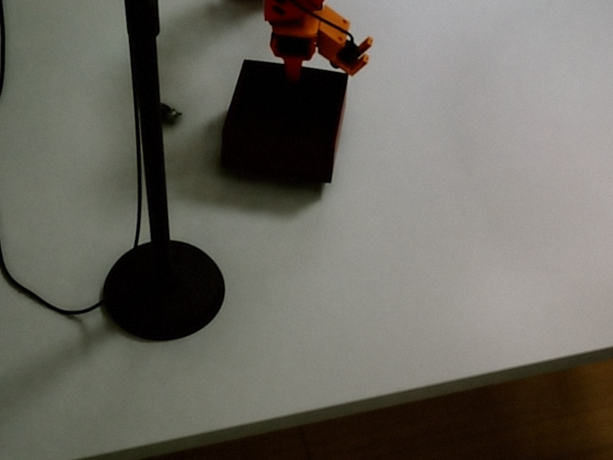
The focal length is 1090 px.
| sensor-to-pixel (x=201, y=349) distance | 1.04 m |
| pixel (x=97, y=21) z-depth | 1.34 m |
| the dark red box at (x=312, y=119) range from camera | 1.22 m |
